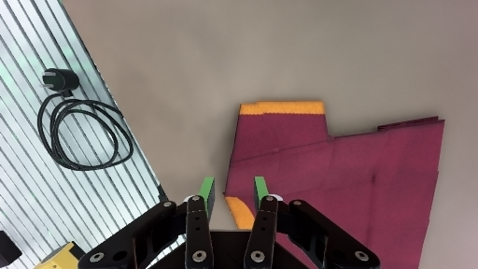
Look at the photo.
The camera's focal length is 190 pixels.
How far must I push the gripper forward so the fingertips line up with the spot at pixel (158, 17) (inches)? 2.1 in
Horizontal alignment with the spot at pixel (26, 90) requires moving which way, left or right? Left
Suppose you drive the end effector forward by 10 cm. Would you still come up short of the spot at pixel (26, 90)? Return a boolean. True
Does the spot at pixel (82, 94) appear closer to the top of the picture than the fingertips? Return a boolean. True
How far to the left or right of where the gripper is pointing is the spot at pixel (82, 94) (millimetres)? 273 mm left
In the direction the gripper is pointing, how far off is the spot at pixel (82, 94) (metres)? 0.179 m
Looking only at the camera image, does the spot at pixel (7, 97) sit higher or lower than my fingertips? Higher
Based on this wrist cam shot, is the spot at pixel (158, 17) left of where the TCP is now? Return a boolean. True
